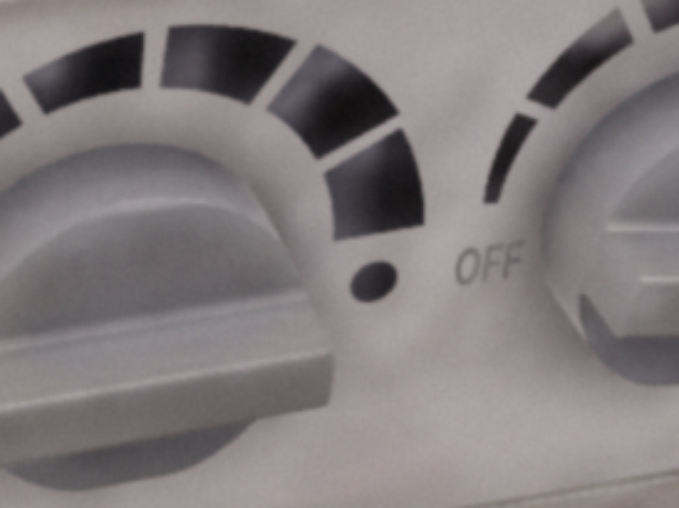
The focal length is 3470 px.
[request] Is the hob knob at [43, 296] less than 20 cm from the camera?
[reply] nope
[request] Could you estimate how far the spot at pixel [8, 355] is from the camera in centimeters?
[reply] 36.0
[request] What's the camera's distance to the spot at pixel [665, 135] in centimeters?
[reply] 38.2
